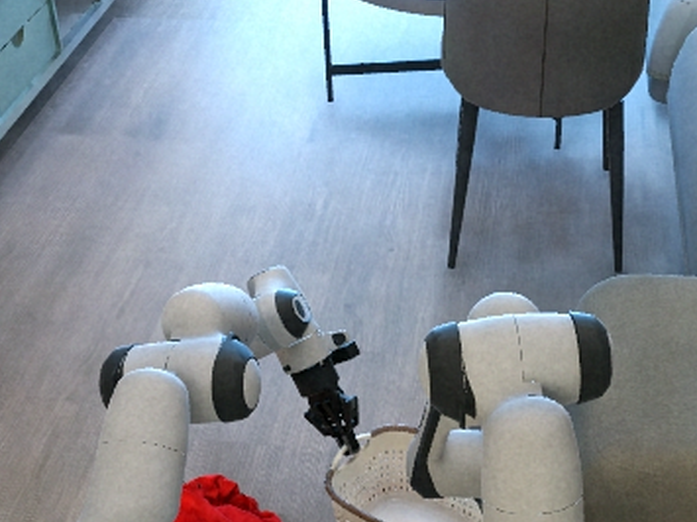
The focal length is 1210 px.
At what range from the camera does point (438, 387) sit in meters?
1.31

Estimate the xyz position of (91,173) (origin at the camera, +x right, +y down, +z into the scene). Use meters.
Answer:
(-0.689, -0.233, 3.282)

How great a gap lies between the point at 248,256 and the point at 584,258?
800mm

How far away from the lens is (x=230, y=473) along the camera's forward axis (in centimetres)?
228.8

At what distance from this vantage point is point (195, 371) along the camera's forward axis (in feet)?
5.15

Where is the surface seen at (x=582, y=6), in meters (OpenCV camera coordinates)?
(0.454, -0.493, 2.357)

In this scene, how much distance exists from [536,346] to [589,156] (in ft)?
6.66

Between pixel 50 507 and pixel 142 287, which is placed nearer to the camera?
pixel 50 507

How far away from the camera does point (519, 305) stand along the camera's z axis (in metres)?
1.43

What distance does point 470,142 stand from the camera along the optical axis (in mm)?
2700

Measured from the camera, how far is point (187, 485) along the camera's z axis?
214.1 cm

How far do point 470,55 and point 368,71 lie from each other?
1036 millimetres

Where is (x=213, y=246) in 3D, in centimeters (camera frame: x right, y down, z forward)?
(-32.9, -3.5, 295.6)

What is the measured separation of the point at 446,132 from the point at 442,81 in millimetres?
327

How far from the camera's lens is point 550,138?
10.956 feet

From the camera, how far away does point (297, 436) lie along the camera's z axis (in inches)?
93.19

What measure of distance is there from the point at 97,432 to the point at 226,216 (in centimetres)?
82.5

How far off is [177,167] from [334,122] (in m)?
0.48

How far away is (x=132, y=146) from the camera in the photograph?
3.40 metres
